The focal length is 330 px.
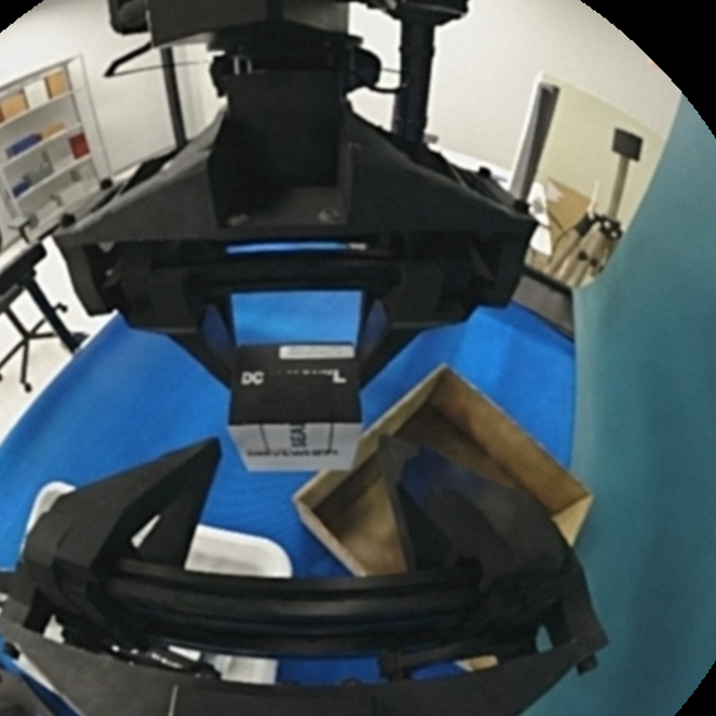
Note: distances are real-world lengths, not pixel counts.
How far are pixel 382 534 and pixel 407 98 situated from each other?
521 millimetres

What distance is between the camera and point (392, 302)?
10.5 cm

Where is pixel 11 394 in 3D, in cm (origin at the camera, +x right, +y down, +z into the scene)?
(-180.1, 11.8, 103.7)

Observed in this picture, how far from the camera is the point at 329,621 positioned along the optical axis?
57 mm

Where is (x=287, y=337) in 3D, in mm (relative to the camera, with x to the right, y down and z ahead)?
(-95, -28, 441)

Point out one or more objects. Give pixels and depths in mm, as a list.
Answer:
- box (275,425): 132 mm

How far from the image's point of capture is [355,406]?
0.14m

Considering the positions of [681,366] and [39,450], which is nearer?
[681,366]

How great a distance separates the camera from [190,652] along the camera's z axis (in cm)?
12.1

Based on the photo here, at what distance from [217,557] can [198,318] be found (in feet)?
0.85

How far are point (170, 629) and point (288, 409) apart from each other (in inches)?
3.83

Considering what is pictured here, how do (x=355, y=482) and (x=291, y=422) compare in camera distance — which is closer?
(x=291, y=422)

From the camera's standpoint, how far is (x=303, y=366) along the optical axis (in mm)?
151

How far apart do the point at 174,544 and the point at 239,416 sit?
0.06 m

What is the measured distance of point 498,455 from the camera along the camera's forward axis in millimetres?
348

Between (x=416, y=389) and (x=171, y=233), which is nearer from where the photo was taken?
(x=171, y=233)

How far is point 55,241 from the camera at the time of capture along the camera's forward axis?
6.7cm

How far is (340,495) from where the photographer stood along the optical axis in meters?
0.31
